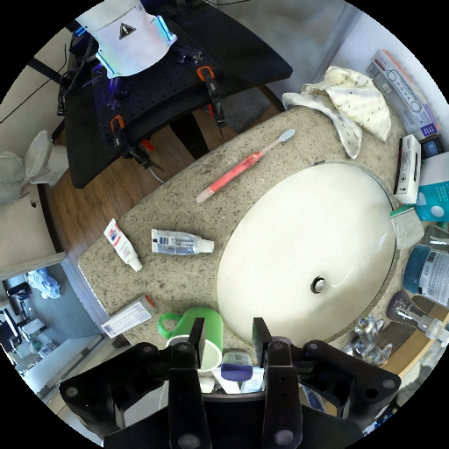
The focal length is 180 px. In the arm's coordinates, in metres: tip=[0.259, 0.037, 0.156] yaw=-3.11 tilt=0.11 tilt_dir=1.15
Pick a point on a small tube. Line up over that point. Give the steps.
Small tube: pixel (183, 242)
Where the gripper would land: (231, 258)
Gap right in the image: about -0.069 m
Gap up in the image: about 0.045 m
Image right, in the arm's axes = (cos(yaw), sin(yaw)) = (cos(-3.11), sin(-3.11)) = (-1.000, -0.032)
Image up, in the arm's axes = (-sin(yaw), cos(yaw)) = (0.032, -1.000)
Move = gap right * image right + gap up * image up = -0.069 * (-1.000, -0.032) + 0.045 * (0.032, -1.000) = (0.070, -0.043) m
New position = tip + move = (0.259, 0.037) + (0.070, -0.043) = (0.329, -0.006) m
Length of the move = sqrt(0.070^2 + (-0.043)^2) = 0.082 m
Already lined up (within 0.02 m)? 0.082 >= 0.02, so no
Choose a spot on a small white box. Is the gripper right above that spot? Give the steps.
Small white box: pixel (409, 188)
Where the gripper would land: (231, 258)
Gap right in the image: about 0.348 m
Gap up in the image: about 0.143 m
Image right, in the arm's axes = (cos(yaw), sin(yaw)) = (cos(-3.11), sin(-3.11)) = (-1.000, -0.032)
Image up, in the arm's axes = (-sin(yaw), cos(yaw)) = (0.032, -1.000)
Move = gap right * image right + gap up * image up = 0.348 * (-1.000, -0.032) + 0.143 * (0.032, -1.000) = (-0.343, -0.154) m
New position = tip + move = (0.259, 0.037) + (-0.343, -0.154) = (-0.084, -0.117) m
Length of the move = sqrt((-0.343)^2 + (-0.154)^2) = 0.376 m
Lined up (within 0.02 m)? 0.376 >= 0.02, so no
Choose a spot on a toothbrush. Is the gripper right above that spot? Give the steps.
Toothbrush: pixel (199, 199)
Where the gripper would land: (231, 258)
Gap right in the image: about -0.046 m
Gap up in the image: about 0.107 m
Image right, in the arm's axes = (cos(yaw), sin(yaw)) = (cos(-3.11), sin(-3.11)) = (-1.000, -0.032)
Image up, in the arm's axes = (-sin(yaw), cos(yaw)) = (0.032, -1.000)
Move = gap right * image right + gap up * image up = -0.046 * (-1.000, -0.032) + 0.107 * (0.032, -1.000) = (0.049, -0.106) m
New position = tip + move = (0.259, 0.037) + (0.049, -0.106) = (0.308, -0.069) m
Length of the move = sqrt(0.049^2 + (-0.106)^2) = 0.117 m
Lined up (within 0.02 m)? 0.117 >= 0.02, so no
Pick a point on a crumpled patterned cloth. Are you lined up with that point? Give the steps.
Crumpled patterned cloth: pixel (345, 95)
Where the gripper would land: (231, 258)
Gap right in the image: about 0.186 m
Gap up in the image: about 0.281 m
Image right, in the arm's axes = (cos(yaw), sin(yaw)) = (cos(-3.11), sin(-3.11)) = (-1.000, -0.032)
Image up, in the arm's axes = (-sin(yaw), cos(yaw)) = (0.032, -1.000)
Move = gap right * image right + gap up * image up = 0.186 * (-1.000, -0.032) + 0.281 * (0.032, -1.000) = (-0.177, -0.287) m
New position = tip + move = (0.259, 0.037) + (-0.177, -0.287) = (0.082, -0.250) m
Length of the move = sqrt((-0.177)^2 + (-0.287)^2) = 0.337 m
Lined up (within 0.02 m)? 0.337 >= 0.02, so no
